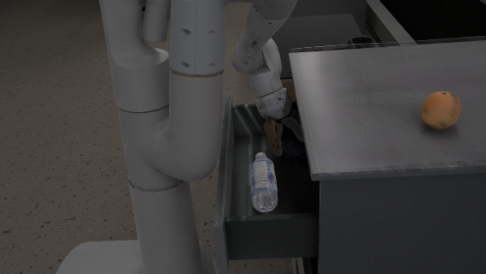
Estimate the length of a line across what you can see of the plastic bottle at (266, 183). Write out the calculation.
True size: about 6.3 cm
Opposite edges: (250, 184), (276, 183)
Apparent size = sqrt((276 - 250)^2 + (184 - 183)^2) = 26 px
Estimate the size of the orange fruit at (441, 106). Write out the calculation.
True size: about 7.2 cm
Opposite edges: (441, 91), (441, 129)
Apparent size = 129 - 91 = 38 px
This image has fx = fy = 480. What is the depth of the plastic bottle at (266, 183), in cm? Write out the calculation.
Distance = focal length * true size / apparent size = 480 * 6.3 / 26 = 116.3 cm
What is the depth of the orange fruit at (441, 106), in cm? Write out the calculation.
Distance = focal length * true size / apparent size = 480 * 7.2 / 38 = 90.9 cm
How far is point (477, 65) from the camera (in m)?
1.188
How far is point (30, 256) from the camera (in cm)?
200.1
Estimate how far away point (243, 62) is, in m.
1.228
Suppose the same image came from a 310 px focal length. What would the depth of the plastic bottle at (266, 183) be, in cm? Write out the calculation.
Distance = focal length * true size / apparent size = 310 * 6.3 / 26 = 75.1 cm
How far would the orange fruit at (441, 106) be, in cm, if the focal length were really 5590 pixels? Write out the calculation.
Distance = focal length * true size / apparent size = 5590 * 7.2 / 38 = 1059.2 cm
